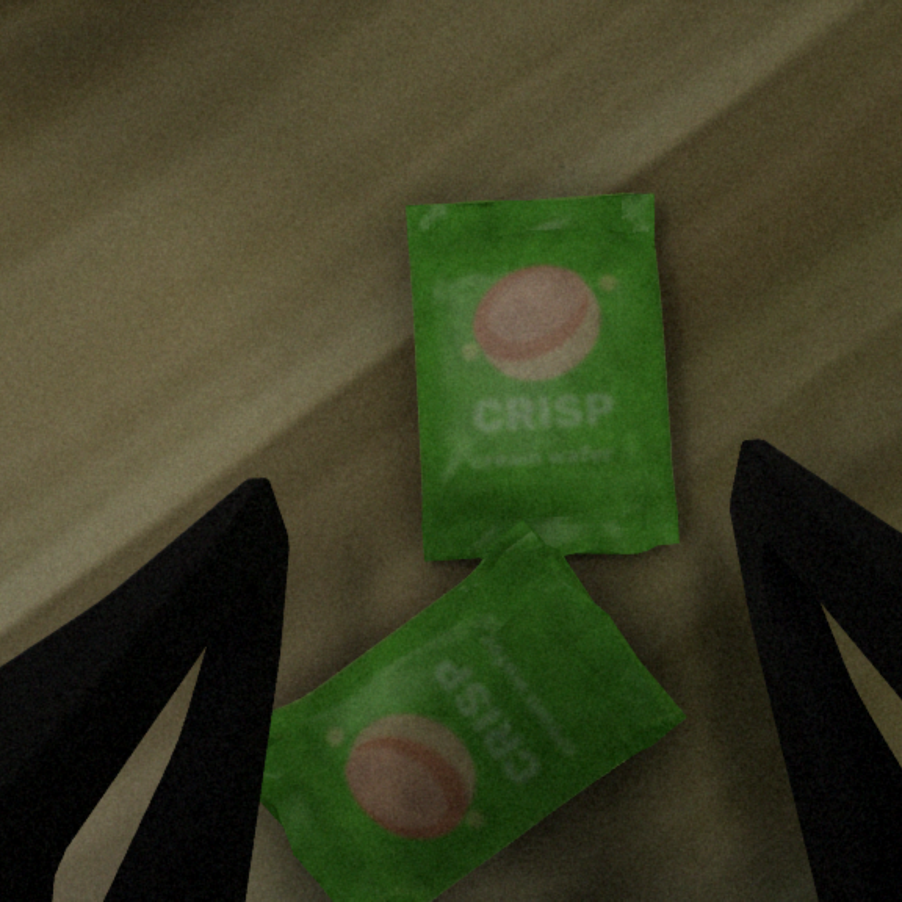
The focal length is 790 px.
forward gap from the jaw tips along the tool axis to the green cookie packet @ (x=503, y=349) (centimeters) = 4.4
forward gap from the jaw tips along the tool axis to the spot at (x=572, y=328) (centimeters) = 4.6
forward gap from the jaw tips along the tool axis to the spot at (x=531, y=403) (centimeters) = 3.6
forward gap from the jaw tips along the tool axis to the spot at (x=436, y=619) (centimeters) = 0.8
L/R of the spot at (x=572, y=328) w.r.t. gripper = right
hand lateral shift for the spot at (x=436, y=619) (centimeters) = 1.4 left
